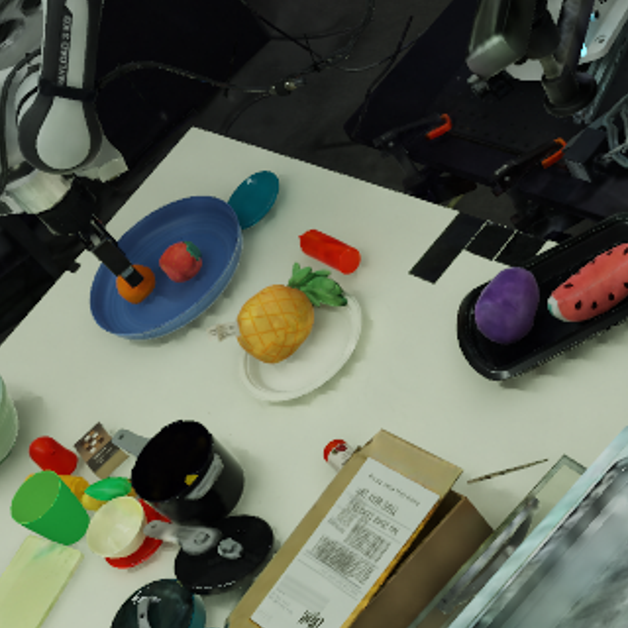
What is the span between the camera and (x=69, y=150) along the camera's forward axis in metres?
1.652

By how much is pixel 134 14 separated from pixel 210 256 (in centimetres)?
177.8

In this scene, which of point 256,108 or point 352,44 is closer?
point 352,44

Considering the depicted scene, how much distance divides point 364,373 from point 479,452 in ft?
0.726

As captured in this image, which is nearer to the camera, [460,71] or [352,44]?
[352,44]

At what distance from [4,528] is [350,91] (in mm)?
1904

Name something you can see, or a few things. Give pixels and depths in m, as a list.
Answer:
- purple rounded toy (503, 297): 1.514 m
- small teal plate (260, 191): 1.970 m
- white plate (309, 366): 1.699 m
- brown cardboard box (348, 562): 1.315 m

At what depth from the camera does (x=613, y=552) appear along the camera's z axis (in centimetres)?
107.6

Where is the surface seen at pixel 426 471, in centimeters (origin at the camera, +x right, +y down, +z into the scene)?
(11.2, 15.6, 134.0)

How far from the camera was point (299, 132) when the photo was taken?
3439mm

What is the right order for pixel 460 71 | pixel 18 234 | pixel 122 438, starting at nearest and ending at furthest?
pixel 122 438, pixel 460 71, pixel 18 234

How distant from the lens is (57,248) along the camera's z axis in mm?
3668

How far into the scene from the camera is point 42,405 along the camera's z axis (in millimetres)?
1931

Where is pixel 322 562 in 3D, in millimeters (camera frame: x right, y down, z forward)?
(8, 245, 1332)

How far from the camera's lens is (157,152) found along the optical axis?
371.4cm

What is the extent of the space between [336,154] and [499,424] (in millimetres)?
1890

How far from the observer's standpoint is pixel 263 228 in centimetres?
192.8

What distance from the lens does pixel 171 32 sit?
3.627 metres
